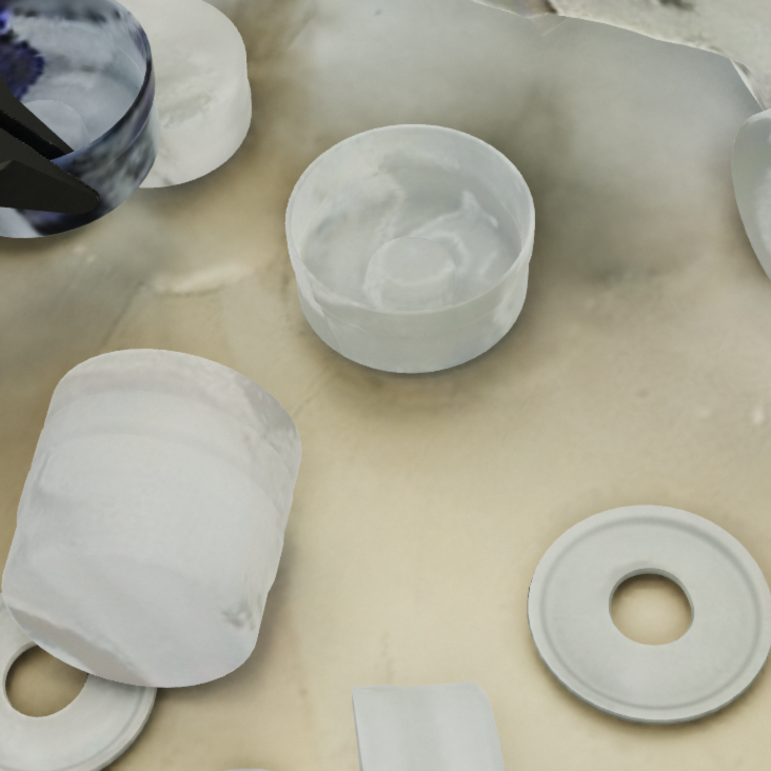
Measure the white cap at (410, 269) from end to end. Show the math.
True size ≈ 6.6 cm
Edges: (410, 124), (410, 372)
Size in the image = 372 - 124 = 248 px
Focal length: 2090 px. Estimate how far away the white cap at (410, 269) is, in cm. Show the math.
Distance = focal length · true size / size in the image = 2090 · 6.6 / 248 = 55.6 cm
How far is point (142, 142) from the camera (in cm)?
49.4
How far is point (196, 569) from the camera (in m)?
0.43
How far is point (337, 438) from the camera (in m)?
0.52
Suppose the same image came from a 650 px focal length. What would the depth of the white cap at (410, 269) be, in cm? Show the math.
Distance = focal length · true size / size in the image = 650 · 6.6 / 248 = 17.3 cm
